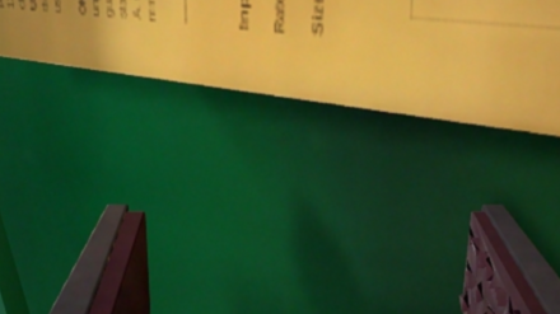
Prompt: How far back from the lens is the spot at (430, 268)? (Unit: millimeters)
Response: approx. 259 mm

Prompt: How far back from the lens is the spot at (84, 20)? (Unit: millimeters)
Response: approx. 194 mm

Prompt: How far back from the lens is the spot at (444, 174)? (Unit: millimeters)
Response: approx. 250 mm

Prompt: How far back from the lens is the spot at (280, 135)? (Unit: millimeters)
Response: approx. 282 mm

Prompt: How far back from the lens is the spot at (262, 232)? (Unit: millimeters)
Response: approx. 295 mm

Prompt: How far back from the lens is the spot at (36, 313)? (Unit: millimeters)
Response: approx. 386 mm

